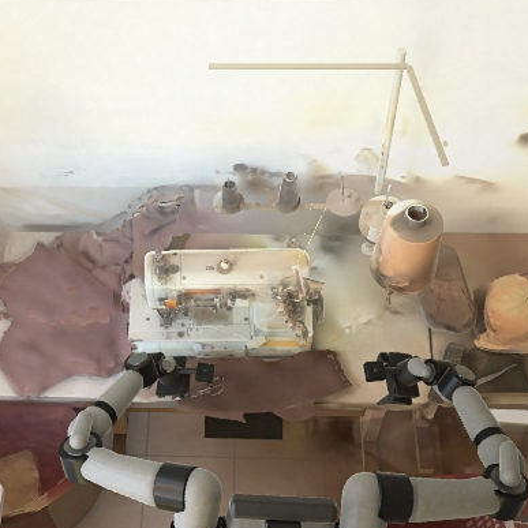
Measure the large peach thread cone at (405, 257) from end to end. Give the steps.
Actual size: about 23.5 cm
Edge pixels: (393, 292), (426, 202)
Apparent size = sqrt((426 - 393)^2 + (292 - 202)^2) = 96 px
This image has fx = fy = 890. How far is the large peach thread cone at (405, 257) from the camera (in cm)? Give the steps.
Distance from the camera = focal length * actual size / apparent size = 890 * 23.5 / 96 = 217.9 cm
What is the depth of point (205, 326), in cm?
224.8
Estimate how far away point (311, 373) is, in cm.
225.4
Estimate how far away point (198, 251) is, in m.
2.092
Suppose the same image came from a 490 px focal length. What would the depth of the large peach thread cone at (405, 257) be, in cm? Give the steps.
Distance from the camera = focal length * actual size / apparent size = 490 * 23.5 / 96 = 119.9 cm
